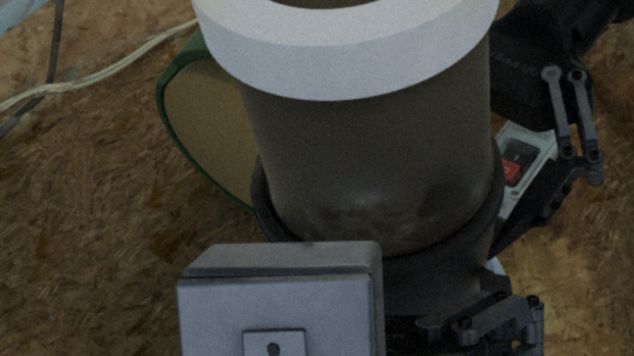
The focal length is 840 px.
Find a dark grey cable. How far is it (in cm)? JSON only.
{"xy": [59, 21], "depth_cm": 83.5}
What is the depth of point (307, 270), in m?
0.167
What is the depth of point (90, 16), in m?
0.882
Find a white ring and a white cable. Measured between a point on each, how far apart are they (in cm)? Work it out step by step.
White ring: at (389, 30), depth ≈ 26.9 cm
White cable: at (15, 98), depth ≈ 75.9 cm
Difference in the image plane ≈ 34.1 cm
Depth difference = 75.9 - 26.9 = 49.0 cm
Straight-line distance = sqrt(difference in the image plane^2 + depth difference^2) = sqrt(34.1^2 + 49.0^2) = 59.7 cm
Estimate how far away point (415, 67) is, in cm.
28.1
